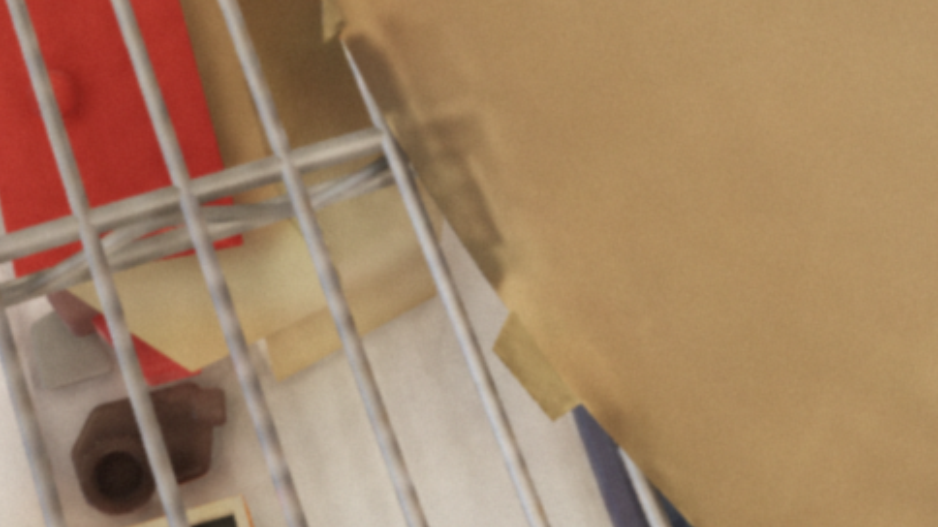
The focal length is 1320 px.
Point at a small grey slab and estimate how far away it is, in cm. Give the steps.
Position in the image: (61, 365)
Opposite edges: (35, 355), (100, 337)
Apparent size = sqrt((100 - 35)^2 + (355 - 337)^2) = 67 px
Physical size: about 3.4 cm
Depth = focal length * physical size / apparent size = 1320 * 3.4 / 67 = 67.0 cm
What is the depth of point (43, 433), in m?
0.67
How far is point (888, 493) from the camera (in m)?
0.20
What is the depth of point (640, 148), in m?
0.22
